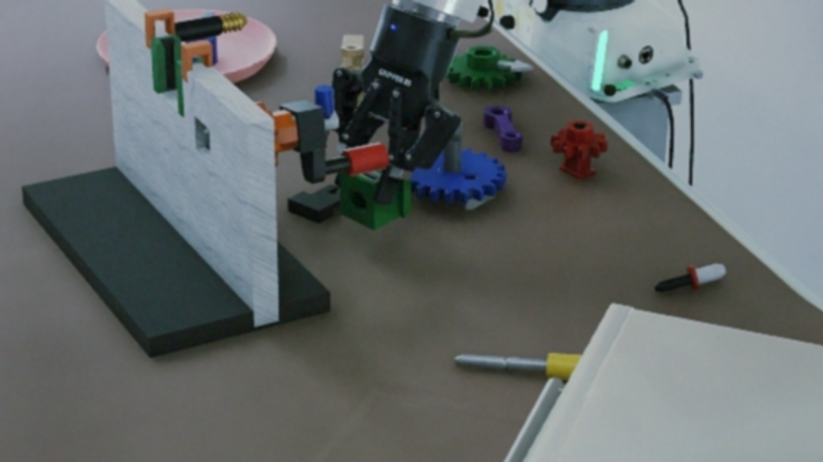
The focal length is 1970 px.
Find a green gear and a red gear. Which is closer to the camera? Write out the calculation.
Green gear: at (479, 59), depth ≈ 216.9 cm
Red gear: at (569, 141), depth ≈ 196.2 cm
Comparison: 196.2 < 216.9
Closer: red gear
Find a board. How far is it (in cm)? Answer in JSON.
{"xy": [148, 218], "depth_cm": 183.6}
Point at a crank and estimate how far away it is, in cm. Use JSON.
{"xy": [356, 158], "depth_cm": 171.0}
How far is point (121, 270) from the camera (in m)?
1.749
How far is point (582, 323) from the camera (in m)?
1.726
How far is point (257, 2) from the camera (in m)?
2.383
